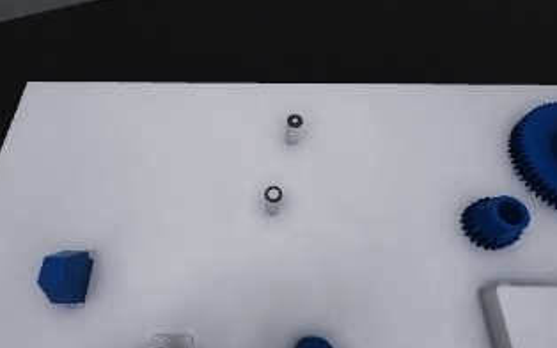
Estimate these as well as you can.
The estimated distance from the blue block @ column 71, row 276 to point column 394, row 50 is 21.5 centimeters.
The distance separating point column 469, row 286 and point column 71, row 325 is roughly 17.0 centimeters.
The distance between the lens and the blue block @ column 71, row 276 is 14.0 centimeters.
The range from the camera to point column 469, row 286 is 16.7 centimeters.
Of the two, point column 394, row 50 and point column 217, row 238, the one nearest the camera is point column 217, row 238.
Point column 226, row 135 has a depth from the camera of 19.2 centimeters.
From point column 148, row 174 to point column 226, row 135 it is 4.5 centimeters.
